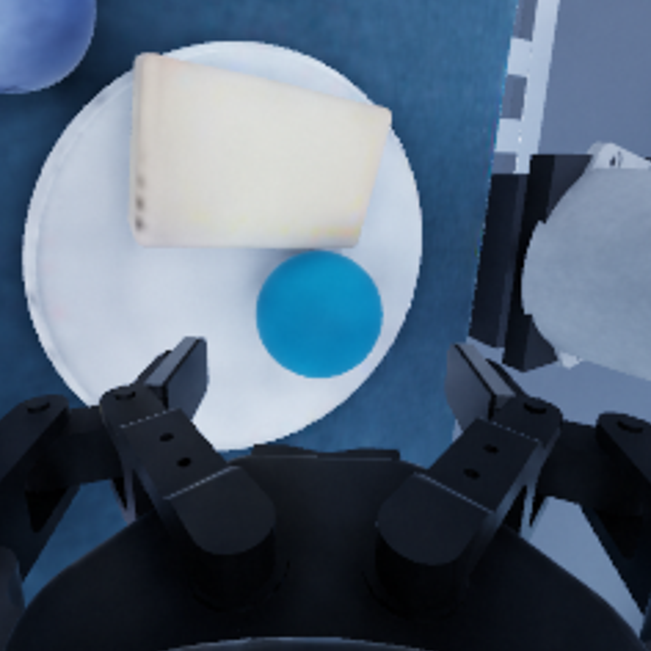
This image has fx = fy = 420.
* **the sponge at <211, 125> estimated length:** 10.6 centimeters.
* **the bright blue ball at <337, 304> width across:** 5.8 centimeters.
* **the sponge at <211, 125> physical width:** 6.7 centimeters.
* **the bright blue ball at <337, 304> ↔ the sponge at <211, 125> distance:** 8.7 centimeters.
